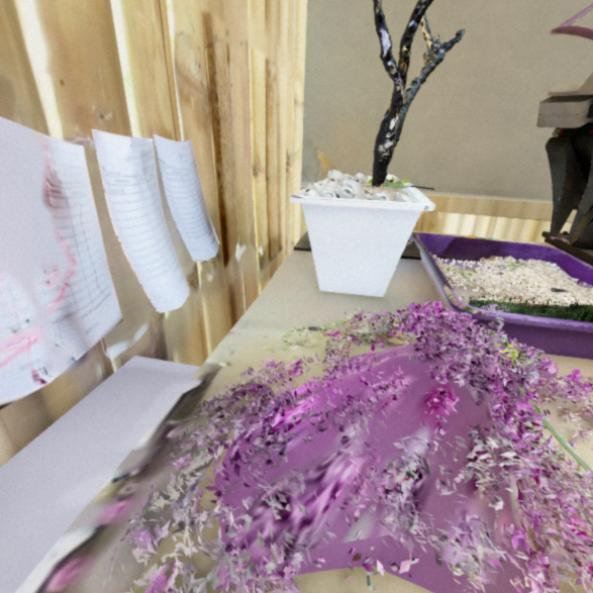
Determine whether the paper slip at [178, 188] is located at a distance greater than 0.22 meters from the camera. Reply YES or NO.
YES

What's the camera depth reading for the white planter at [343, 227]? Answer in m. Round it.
0.36

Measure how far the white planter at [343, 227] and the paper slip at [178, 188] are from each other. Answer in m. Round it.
0.18

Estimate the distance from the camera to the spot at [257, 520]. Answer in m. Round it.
0.15

